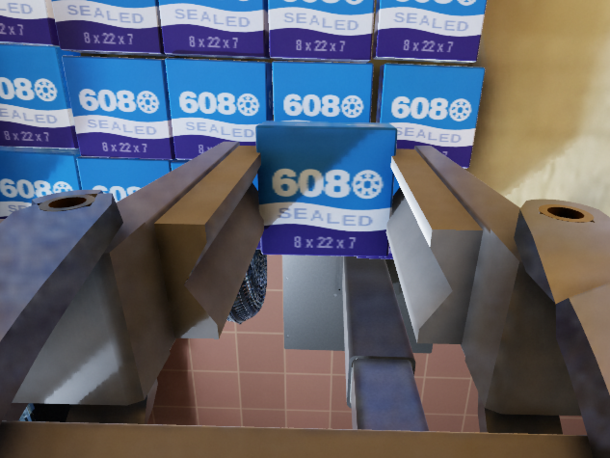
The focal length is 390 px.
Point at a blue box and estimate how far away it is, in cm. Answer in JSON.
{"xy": [310, 187], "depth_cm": 10.4}
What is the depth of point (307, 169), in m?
0.102
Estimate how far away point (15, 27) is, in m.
0.134
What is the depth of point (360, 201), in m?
0.105
